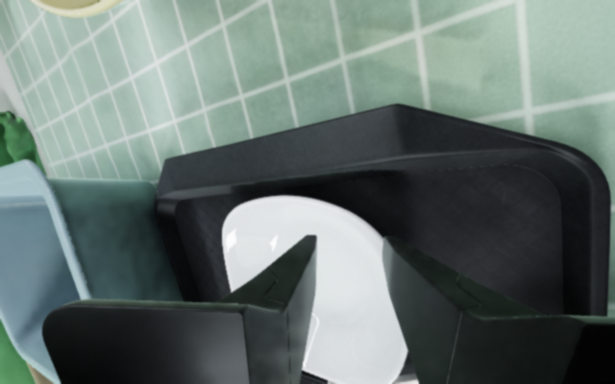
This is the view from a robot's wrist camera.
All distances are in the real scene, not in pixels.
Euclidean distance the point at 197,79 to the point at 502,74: 19.3 cm
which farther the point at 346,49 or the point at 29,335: The point at 29,335
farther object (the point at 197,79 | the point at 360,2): The point at 197,79
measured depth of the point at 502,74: 12.3 cm
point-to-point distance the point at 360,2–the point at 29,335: 53.4 cm
